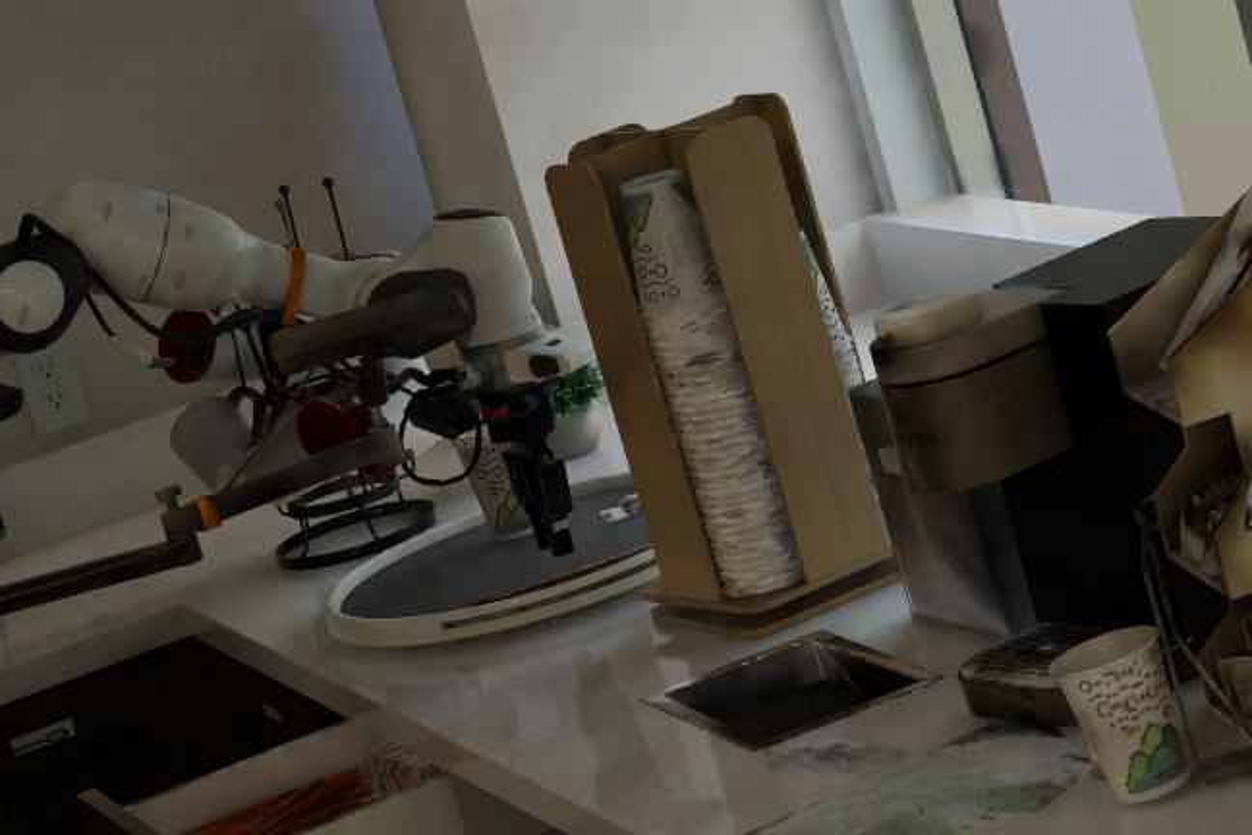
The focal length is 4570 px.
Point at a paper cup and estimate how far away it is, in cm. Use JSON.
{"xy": [1123, 706], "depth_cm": 343.2}
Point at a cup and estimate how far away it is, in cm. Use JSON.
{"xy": [659, 201], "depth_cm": 419.7}
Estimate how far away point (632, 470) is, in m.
4.333
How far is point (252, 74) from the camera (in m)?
5.694
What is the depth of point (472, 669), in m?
4.441
